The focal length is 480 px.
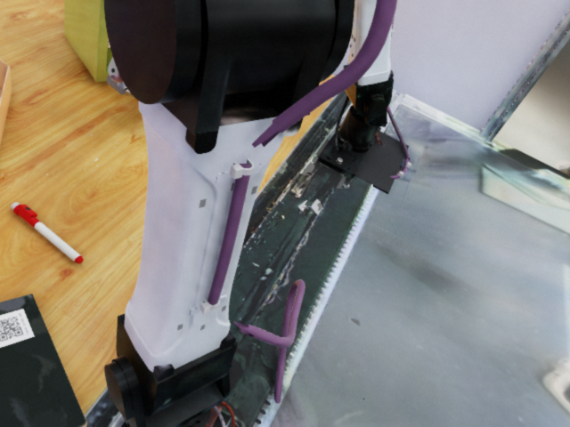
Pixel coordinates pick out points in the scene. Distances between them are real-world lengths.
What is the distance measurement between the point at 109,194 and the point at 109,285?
0.477ft

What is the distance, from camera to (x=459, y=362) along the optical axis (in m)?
0.609

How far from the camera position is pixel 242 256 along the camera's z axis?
620 mm

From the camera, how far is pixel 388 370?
1.858ft

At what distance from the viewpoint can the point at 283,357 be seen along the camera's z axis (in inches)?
19.73

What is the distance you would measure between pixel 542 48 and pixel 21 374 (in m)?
1.014

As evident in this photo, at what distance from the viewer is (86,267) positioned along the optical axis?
53.7cm

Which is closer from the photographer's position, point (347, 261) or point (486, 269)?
point (347, 261)

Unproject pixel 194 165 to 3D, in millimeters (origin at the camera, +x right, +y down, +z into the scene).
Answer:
(-41, -22, 217)

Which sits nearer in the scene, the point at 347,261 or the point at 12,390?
the point at 12,390

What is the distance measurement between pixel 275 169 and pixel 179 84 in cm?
59.5

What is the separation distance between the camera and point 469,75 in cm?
105.0

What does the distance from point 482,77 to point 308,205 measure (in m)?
0.569

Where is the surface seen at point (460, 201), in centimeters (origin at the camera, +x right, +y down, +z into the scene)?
(31.4, -2.2, 87.2)

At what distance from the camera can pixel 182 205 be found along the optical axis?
0.786ft

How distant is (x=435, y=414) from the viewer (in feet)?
1.788

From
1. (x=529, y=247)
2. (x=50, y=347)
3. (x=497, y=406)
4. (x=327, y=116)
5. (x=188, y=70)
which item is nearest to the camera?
(x=188, y=70)

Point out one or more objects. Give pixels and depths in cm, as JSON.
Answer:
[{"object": "white pen", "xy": [58, 242], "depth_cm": 53.7}]
